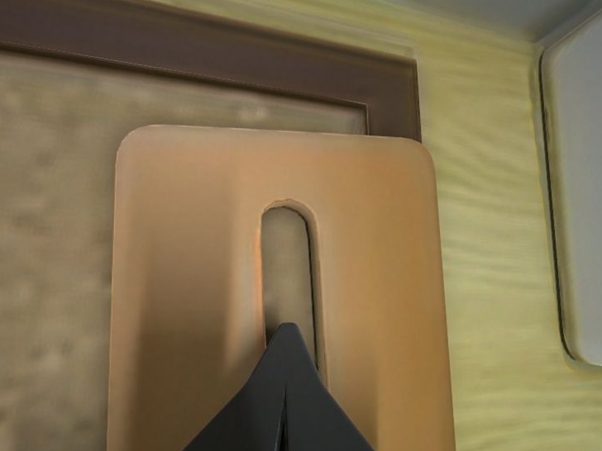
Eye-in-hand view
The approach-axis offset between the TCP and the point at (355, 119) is 84 mm.
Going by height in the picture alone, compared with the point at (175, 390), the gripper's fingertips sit higher.
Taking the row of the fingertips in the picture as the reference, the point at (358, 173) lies above it.
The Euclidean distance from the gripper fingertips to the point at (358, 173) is 67 mm.
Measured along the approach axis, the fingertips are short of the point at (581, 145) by 112 mm.
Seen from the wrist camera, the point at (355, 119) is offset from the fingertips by 25 mm right.
